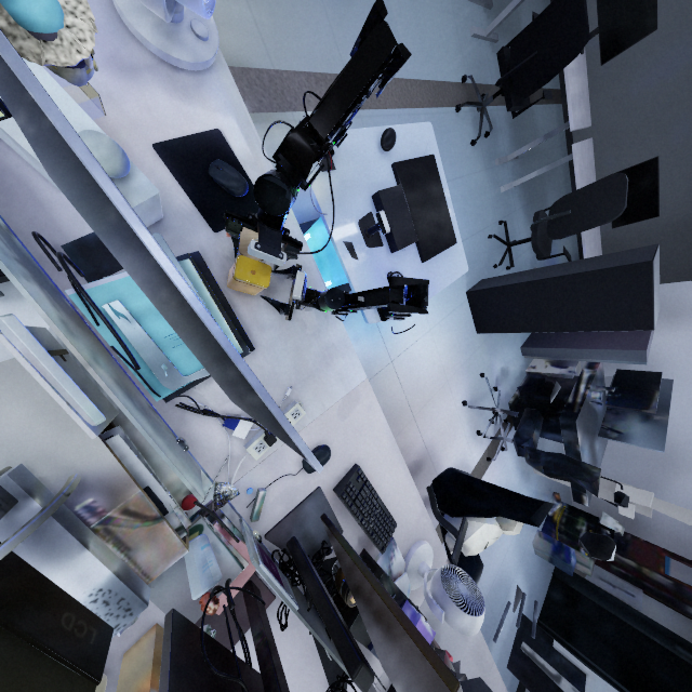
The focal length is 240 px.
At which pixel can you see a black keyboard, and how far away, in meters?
(373, 523), 0.917 meters

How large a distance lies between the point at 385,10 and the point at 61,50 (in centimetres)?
45.1

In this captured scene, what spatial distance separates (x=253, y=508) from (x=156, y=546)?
25.7cm

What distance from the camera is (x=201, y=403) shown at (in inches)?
24.67

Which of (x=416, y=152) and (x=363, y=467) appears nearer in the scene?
(x=363, y=467)

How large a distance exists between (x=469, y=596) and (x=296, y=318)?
1.271 meters

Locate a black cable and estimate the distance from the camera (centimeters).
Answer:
(92, 303), 39.9 centimeters

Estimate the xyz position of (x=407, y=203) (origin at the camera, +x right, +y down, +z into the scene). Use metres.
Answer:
(0.261, -0.608, 1.015)

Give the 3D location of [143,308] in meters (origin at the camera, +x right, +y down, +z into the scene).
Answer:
(-0.415, -0.076, 0.486)

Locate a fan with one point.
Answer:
(452, 591)

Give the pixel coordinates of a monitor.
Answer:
(75, 157)

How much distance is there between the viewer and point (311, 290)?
706 millimetres

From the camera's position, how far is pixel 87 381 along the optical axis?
491mm

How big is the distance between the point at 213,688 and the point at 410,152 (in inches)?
65.36

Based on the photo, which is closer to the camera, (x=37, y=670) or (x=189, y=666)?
(x=37, y=670)

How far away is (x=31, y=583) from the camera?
318 millimetres

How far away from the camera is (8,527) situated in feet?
1.131

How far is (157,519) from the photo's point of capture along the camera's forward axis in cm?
47.7

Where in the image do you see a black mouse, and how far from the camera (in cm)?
[234, 182], 62.5 cm

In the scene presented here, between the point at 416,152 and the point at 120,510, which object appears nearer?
the point at 120,510

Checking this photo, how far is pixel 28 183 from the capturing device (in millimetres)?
458

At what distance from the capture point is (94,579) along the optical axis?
0.396 metres
